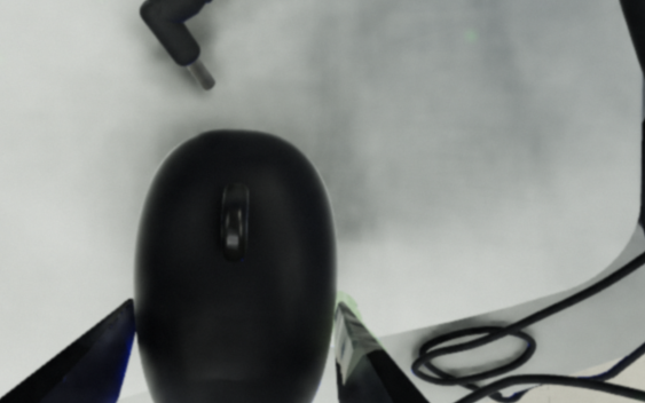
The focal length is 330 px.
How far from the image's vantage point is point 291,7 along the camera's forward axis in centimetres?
10.6

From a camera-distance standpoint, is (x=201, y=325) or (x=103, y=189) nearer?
(x=201, y=325)

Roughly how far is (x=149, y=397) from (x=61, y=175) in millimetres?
180

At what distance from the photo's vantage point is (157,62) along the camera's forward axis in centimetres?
10.3

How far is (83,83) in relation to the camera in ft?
0.329

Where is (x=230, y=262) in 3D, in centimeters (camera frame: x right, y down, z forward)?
(-2.3, 1.5, 7.8)

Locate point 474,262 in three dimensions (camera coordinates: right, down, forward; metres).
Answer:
(0.063, 0.026, 0.150)

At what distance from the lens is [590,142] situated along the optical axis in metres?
0.140

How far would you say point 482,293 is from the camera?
6.16 inches

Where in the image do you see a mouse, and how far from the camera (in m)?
[212, 285], 0.077 m

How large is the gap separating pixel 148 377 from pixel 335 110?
103 millimetres

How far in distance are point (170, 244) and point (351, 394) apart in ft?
0.200

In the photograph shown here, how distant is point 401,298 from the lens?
150mm

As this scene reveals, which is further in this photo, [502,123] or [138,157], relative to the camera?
[502,123]

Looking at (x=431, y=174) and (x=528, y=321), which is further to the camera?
(x=528, y=321)

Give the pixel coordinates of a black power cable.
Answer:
(160,9)

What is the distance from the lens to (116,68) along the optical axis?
3.97 inches

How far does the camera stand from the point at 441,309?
156 mm

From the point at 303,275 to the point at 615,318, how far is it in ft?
0.862
